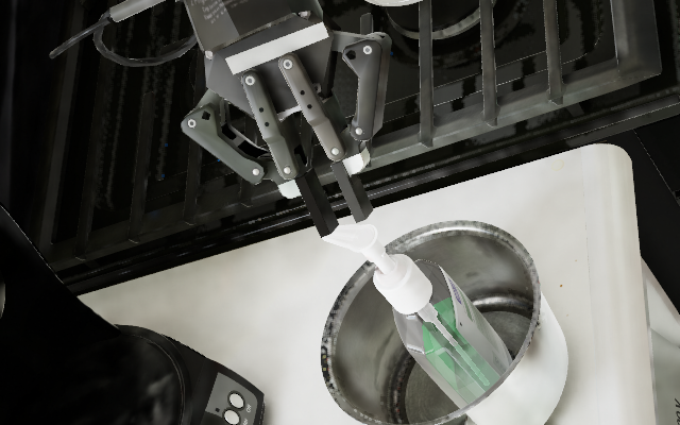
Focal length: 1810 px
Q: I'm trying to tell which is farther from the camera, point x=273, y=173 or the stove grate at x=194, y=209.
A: My answer is the stove grate at x=194, y=209.
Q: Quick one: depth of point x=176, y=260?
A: Roughly 1.44 m from the viewpoint.
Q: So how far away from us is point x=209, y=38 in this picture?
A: Estimated at 1.03 m.
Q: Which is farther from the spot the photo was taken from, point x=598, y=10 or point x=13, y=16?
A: Point x=13, y=16 is farther.
